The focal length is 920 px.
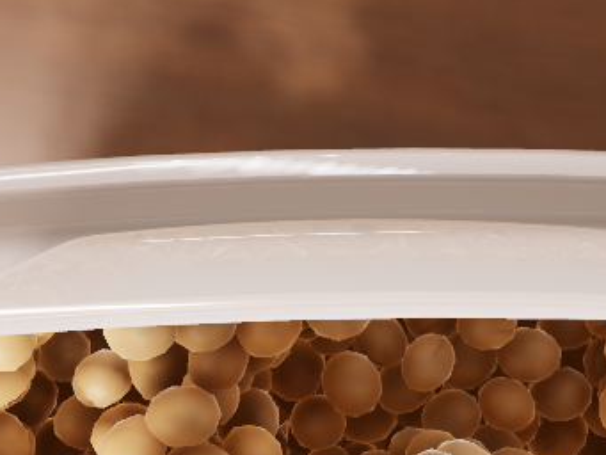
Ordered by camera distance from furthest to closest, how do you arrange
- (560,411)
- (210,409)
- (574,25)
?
(574,25) → (560,411) → (210,409)

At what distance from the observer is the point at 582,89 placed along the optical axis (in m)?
0.132

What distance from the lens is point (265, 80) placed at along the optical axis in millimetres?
132

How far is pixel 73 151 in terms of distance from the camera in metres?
0.135

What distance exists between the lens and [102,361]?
0.096 m

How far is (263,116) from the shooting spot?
0.133 metres

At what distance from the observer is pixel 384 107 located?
0.436 feet

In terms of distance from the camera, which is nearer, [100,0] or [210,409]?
[210,409]

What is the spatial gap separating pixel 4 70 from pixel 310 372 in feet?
0.207

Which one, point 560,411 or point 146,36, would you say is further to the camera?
point 146,36

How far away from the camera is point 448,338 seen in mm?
112

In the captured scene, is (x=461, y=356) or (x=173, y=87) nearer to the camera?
(x=461, y=356)

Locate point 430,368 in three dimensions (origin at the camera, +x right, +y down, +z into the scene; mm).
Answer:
(15, 16, 105)

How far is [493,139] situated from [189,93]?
4.5cm

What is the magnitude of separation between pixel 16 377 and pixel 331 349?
36mm

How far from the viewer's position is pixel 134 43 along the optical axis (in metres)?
0.131

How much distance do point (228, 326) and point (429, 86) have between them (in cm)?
6.1

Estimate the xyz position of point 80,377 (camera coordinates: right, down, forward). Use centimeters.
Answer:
(-2.3, 1.6, 9.6)

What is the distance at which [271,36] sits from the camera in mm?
130

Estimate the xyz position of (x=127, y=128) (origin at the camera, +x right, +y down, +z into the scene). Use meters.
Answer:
(-0.026, -0.014, 0.134)

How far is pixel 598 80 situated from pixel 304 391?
0.206ft

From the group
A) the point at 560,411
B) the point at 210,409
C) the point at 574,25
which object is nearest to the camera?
the point at 210,409

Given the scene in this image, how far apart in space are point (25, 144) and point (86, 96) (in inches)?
0.46
